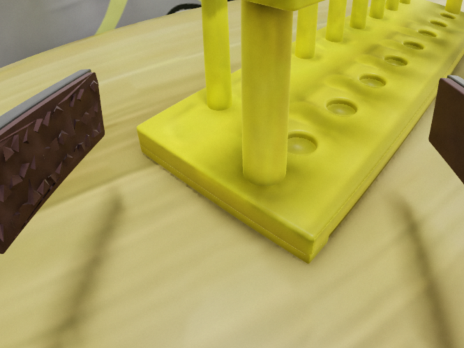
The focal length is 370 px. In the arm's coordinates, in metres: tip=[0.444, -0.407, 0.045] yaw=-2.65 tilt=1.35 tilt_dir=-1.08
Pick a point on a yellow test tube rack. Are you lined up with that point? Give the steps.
Yellow test tube rack: pixel (287, 177)
Going straight down, the gripper lands at: (266, 181)
Offset right in the image ~ 0.005 m
Offset up in the image ~ 0.002 m
Image right, in the arm's axes = (cos(yaw), sin(yaw)) = (cos(-2.65), sin(-2.65)) = (-0.882, -0.472)
Image up, in the arm's axes = (-sin(yaw), cos(yaw)) = (0.472, -0.882)
Move = offset right * image right + offset up * image up = 0.005 * (-0.882, -0.472) + 0.002 * (0.472, -0.882) = (-0.003, -0.004) m
Goal = tip + move = (0.444, -0.407) + (-0.003, -0.004) = (0.441, -0.411) m
Length of the move = sqrt((-0.003)**2 + (-0.004)**2) = 0.005 m
Lined up (within 0.02 m)? 0.005 < 0.02, so yes
